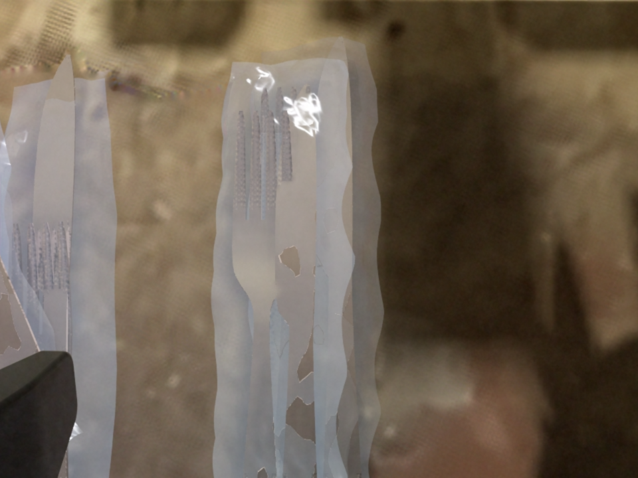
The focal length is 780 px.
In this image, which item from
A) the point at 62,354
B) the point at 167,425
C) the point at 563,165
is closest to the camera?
the point at 62,354

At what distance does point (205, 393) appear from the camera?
265 mm

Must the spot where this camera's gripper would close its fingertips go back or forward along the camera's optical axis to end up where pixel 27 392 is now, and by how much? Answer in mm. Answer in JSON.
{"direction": "back", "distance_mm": 18}

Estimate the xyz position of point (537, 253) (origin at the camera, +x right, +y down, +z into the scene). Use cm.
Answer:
(7.7, 0.5, 27.6)

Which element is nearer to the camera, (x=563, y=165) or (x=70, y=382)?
(x=70, y=382)

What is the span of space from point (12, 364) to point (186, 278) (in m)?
0.174

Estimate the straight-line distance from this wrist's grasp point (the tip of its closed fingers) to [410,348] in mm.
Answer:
160

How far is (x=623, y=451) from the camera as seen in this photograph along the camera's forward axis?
260 millimetres

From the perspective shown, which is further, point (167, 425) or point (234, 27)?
point (234, 27)

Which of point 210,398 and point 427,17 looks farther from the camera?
point 427,17

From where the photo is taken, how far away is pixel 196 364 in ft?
0.876

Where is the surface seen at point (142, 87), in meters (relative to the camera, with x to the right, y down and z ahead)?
(-0.066, -0.057, 0.292)

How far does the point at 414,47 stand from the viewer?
295mm

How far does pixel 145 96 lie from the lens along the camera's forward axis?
291 mm

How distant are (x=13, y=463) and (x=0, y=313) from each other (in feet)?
0.588

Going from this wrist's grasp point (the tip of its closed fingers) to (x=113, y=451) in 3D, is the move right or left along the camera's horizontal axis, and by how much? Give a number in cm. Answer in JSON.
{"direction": "left", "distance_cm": 7.8}

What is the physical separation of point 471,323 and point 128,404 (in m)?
0.120

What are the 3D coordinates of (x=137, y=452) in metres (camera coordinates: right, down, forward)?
(-0.061, 0.071, 0.260)

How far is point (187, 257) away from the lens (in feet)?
0.906

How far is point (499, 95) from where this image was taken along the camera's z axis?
0.291m

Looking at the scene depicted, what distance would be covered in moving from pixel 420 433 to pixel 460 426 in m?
0.014

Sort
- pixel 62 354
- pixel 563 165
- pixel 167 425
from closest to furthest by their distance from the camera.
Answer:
pixel 62 354 → pixel 167 425 → pixel 563 165

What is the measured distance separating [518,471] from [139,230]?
15.3 cm

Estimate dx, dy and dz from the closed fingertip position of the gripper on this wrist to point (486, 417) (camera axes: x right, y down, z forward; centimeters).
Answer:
(4.7, 3.8, 15.2)

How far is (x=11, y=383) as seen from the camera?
9.4cm

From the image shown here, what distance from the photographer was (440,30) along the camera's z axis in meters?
0.297

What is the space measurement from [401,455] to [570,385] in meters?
0.062
